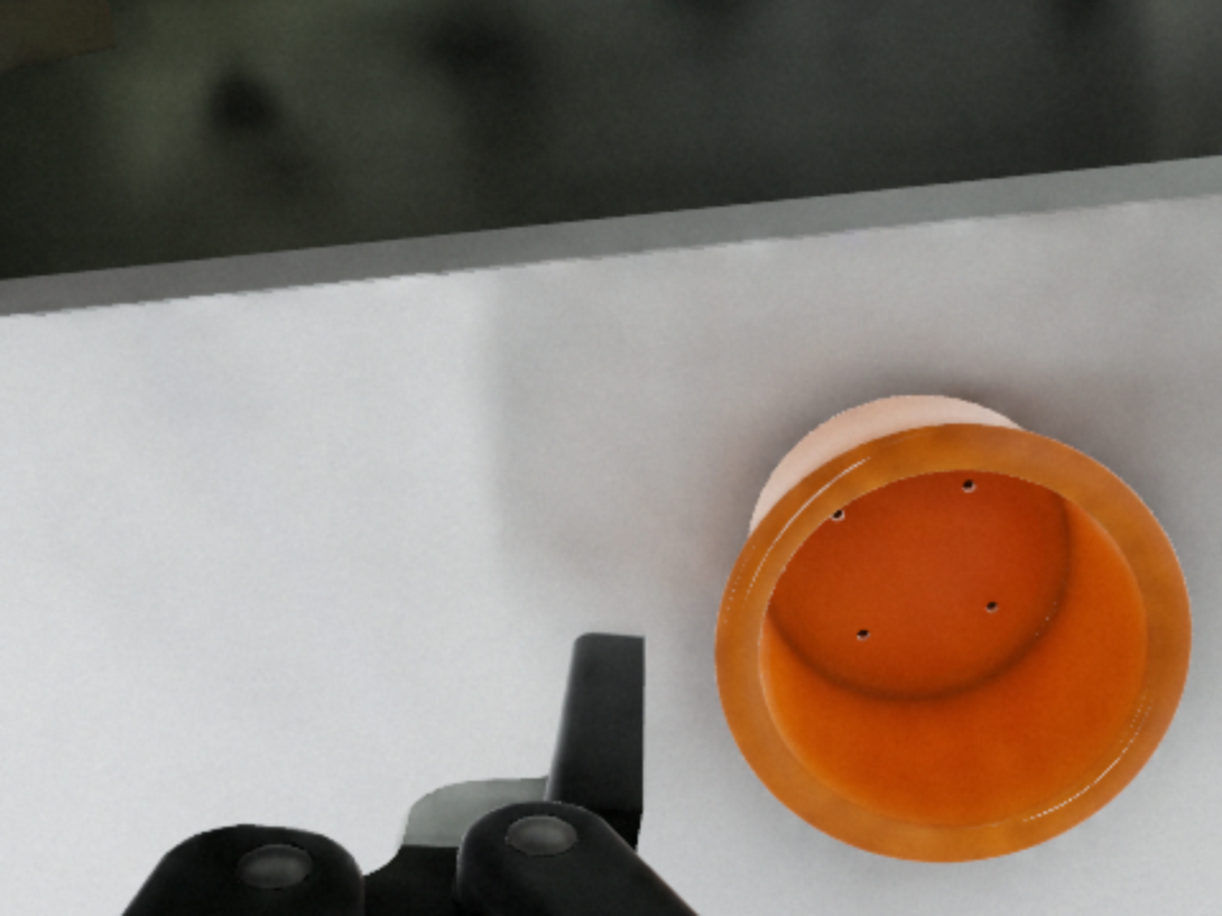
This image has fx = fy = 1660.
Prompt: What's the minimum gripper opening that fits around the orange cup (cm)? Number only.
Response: 5.1

